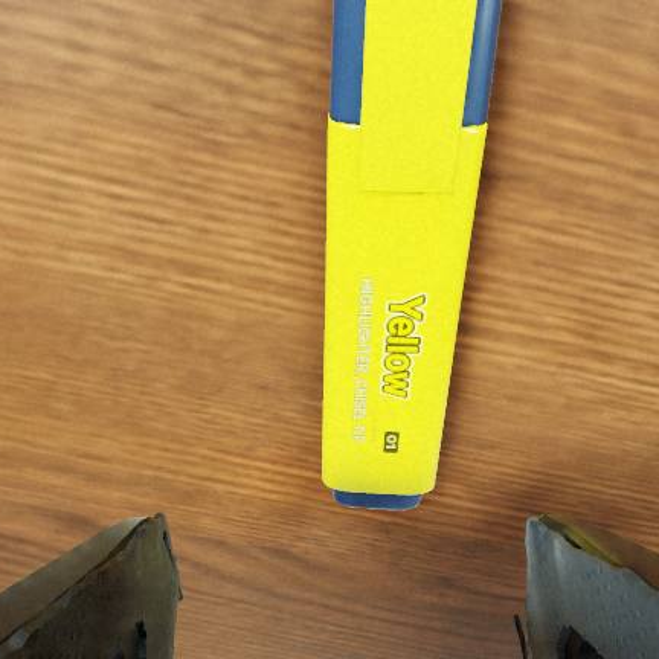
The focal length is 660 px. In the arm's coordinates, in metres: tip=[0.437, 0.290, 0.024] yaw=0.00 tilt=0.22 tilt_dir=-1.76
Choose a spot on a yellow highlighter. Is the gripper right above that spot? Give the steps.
Yellow highlighter: pixel (406, 253)
Going straight down, the gripper lands at: (348, 350)
Offset right in the image ≈ 0.009 m
Offset up in the image ≈ 0.019 m
Image right, in the arm's axes = (cos(yaw), sin(yaw)) = (cos(0.00), sin(0.00)) = (1.000, 0.000)
Image up, in the arm's axes = (-sin(yaw), cos(yaw)) = (0.000, 1.000)
Move = offset right * image right + offset up * image up = 0.009 * (1.000, 0.000) + 0.019 * (0.000, 1.000) = (0.009, 0.019) m
Goal = tip + move = (0.437, 0.290) + (0.009, 0.019) = (0.446, 0.309) m
Length of the move = sqrt(0.009^2 + 0.019^2) = 0.021 m
Lined up (within 0.02 m)? 0.021 >= 0.02, so no
